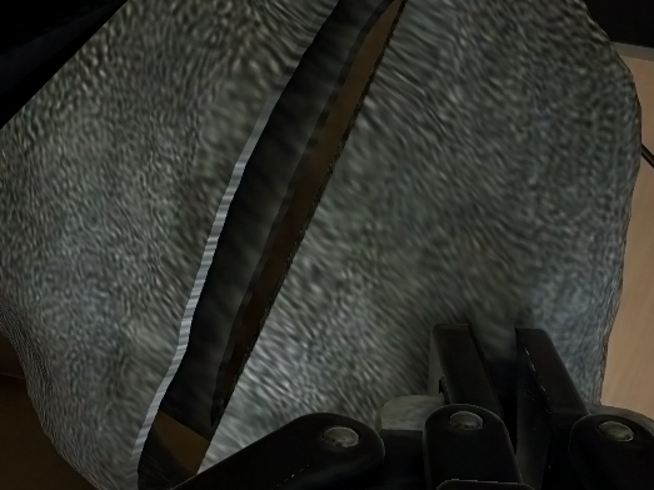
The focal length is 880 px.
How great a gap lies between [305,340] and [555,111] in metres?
0.07

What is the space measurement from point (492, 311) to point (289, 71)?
6.5 centimetres

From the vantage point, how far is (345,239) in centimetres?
18.2

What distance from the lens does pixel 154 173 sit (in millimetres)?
200

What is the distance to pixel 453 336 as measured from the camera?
6.30 inches

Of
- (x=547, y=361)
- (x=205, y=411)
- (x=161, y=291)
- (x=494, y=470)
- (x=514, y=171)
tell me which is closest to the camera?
(x=494, y=470)

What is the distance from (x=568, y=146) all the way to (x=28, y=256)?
0.431ft

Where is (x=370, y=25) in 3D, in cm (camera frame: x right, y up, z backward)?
(1.0, 5.0, -20.1)

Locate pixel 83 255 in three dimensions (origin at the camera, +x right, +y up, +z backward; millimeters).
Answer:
(-59, -3, -212)

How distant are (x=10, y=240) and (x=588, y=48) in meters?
0.14

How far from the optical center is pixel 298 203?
35.5 cm

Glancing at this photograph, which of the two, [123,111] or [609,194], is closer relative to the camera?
[609,194]

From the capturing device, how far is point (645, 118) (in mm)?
887

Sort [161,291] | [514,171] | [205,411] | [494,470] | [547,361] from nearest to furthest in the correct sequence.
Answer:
[494,470] < [547,361] < [514,171] < [161,291] < [205,411]

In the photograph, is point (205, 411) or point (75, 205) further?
point (205, 411)

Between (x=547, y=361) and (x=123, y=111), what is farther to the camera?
(x=123, y=111)

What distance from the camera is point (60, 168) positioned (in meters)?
0.21

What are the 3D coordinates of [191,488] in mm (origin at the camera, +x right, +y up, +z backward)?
(-16, -29, -106)

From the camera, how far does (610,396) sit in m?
0.97

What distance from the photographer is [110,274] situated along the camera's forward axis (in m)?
0.21

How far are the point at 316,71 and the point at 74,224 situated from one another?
6.8 centimetres

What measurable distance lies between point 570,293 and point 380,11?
77mm

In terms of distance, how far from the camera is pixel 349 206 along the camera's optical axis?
0.595ft
